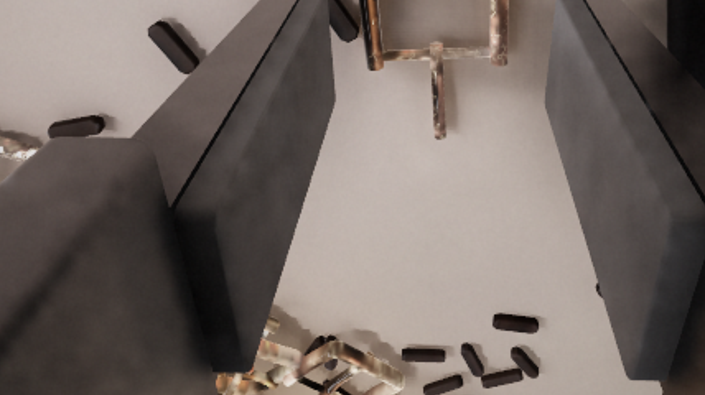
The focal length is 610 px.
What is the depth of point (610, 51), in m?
0.066
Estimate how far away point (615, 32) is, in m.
0.070
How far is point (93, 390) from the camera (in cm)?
3.3
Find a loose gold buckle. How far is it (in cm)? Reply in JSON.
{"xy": [499, 53], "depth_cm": 10.0}
